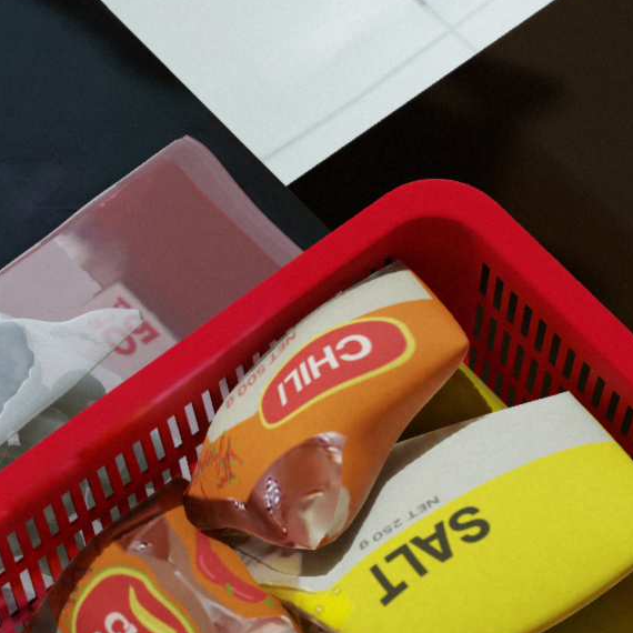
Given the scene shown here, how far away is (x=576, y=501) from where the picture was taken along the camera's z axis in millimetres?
827

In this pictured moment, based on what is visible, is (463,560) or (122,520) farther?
(122,520)

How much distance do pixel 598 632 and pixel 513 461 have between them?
0.072 meters

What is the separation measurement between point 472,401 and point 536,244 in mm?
68

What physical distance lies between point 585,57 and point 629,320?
0.524ft

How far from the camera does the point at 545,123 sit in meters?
1.171

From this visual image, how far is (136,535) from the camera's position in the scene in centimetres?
85.6

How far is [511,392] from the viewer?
109.2 cm

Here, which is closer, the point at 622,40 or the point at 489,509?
the point at 489,509

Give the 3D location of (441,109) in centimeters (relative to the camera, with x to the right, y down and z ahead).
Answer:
(6.4, -10.7, 117.4)

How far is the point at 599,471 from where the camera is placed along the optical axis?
0.842m

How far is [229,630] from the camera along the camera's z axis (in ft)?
2.677

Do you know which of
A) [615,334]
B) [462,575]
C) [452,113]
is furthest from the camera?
[452,113]

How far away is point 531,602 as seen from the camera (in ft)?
2.623

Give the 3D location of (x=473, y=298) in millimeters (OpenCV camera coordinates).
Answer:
(64, -7, 919)

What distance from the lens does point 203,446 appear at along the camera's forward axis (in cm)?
86.0

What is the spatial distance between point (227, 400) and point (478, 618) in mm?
135

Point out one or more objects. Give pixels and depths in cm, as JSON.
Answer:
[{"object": "orange sauce pouch", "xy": [320, 393], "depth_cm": 83.4}, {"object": "red basket", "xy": [411, 215], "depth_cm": 88.9}, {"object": "yellow salt packet", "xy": [466, 524], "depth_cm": 81.7}]
